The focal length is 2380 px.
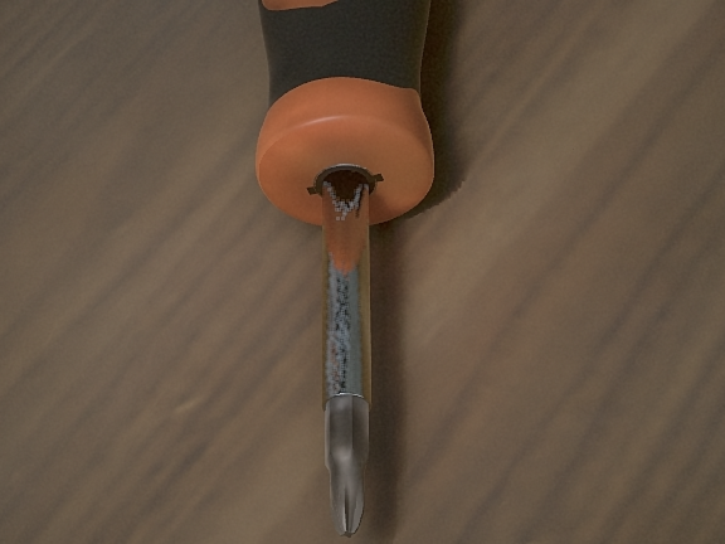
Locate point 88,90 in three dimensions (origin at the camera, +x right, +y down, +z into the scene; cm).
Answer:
(-5.6, -3.7, 48.5)

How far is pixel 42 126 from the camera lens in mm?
482

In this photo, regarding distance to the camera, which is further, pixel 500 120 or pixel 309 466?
pixel 500 120

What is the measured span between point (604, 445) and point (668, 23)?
94 mm

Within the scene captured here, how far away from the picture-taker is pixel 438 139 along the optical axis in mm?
449

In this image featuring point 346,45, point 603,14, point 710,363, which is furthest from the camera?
point 603,14

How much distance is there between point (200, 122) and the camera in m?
0.470

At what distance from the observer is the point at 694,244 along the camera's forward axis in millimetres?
416

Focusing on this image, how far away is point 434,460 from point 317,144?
0.060m

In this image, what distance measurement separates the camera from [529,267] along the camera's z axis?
42.4 cm

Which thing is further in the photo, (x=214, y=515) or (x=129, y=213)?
(x=129, y=213)

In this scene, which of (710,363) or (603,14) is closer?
(710,363)

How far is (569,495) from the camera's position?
0.393 m

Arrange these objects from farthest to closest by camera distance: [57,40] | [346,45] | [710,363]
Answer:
[57,40]
[346,45]
[710,363]

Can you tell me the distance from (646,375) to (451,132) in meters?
0.071

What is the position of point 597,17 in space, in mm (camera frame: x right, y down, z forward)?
(45, -49, 455)

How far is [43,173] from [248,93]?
0.144 ft

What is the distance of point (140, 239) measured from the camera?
456 mm

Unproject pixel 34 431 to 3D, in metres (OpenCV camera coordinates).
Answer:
(-0.060, 0.029, 0.435)

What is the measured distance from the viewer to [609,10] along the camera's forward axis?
45.5 cm

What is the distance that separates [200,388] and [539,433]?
0.066 metres

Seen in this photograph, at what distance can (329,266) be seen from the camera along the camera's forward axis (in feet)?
1.353
